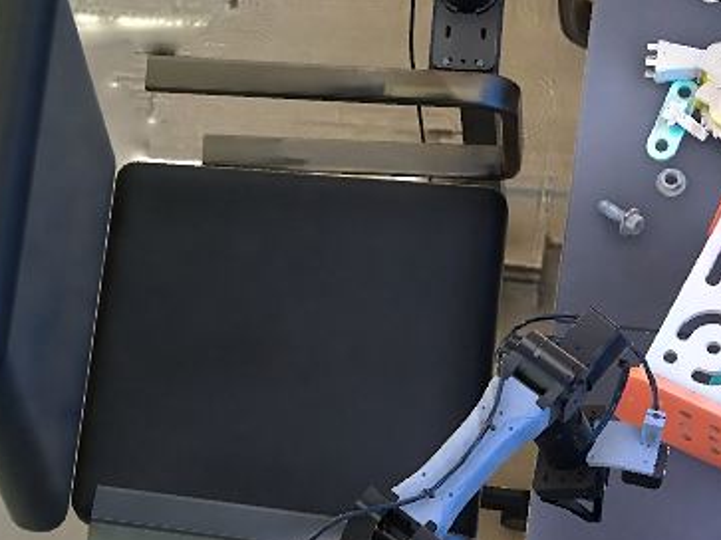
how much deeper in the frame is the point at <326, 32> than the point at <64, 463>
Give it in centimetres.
85 cm
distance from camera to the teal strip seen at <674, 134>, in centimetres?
437 cm
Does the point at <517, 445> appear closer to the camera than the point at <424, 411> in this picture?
Yep
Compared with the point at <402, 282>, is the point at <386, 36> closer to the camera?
Nope
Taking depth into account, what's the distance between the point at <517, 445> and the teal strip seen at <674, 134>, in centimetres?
67 cm
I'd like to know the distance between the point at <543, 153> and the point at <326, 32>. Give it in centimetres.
34 cm
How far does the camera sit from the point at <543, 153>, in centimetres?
514 cm
